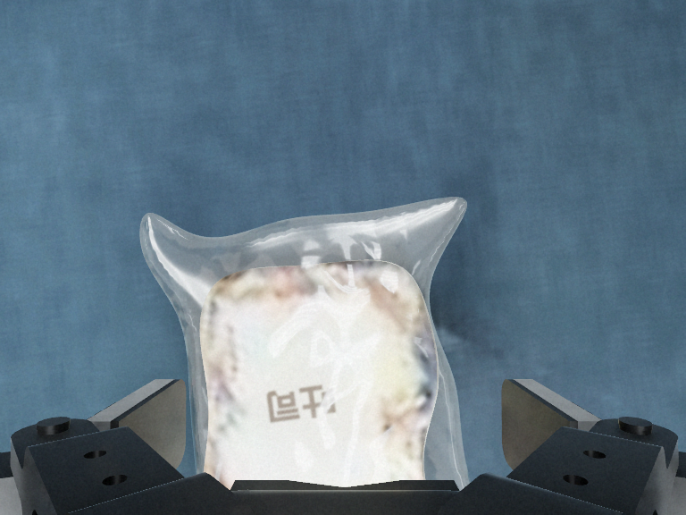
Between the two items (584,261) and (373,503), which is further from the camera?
(584,261)

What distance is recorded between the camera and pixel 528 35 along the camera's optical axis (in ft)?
0.572

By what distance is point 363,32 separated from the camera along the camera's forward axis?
0.174m

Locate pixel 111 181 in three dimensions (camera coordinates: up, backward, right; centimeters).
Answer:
(2.8, -17.3, -8.7)

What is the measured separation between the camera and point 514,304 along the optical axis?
17.2 centimetres

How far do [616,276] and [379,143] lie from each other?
102 millimetres

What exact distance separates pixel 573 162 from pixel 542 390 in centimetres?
10.1

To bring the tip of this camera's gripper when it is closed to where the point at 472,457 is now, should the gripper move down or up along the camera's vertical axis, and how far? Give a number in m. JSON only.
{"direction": "down", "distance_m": 0.031}

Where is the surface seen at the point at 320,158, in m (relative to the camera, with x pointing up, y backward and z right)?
(0.037, -0.173, -0.009)

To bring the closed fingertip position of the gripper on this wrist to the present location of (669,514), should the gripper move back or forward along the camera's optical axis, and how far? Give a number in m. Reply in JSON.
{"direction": "back", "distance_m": 0.057}

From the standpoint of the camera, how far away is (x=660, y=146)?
173 millimetres

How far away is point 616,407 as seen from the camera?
171mm

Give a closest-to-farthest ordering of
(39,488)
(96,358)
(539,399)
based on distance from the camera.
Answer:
(39,488) < (539,399) < (96,358)

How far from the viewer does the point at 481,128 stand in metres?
0.174

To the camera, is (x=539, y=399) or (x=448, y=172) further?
(x=448, y=172)

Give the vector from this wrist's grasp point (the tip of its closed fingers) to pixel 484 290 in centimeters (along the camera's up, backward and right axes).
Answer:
(3.1, -4.2, 5.3)

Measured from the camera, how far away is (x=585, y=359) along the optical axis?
0.562ft

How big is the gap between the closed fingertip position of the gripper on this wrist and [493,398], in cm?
7.0

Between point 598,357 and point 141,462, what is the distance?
16.8cm

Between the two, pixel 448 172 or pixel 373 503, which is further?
pixel 448 172

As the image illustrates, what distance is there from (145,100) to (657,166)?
0.641ft

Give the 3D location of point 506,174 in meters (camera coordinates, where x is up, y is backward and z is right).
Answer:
(0.031, -0.173, 0.061)

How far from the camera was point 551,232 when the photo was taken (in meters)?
0.173

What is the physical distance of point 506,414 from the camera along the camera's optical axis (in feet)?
0.394

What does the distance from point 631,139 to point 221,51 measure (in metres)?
0.159

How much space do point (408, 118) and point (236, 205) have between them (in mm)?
73

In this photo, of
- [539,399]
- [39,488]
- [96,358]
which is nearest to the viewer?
[39,488]
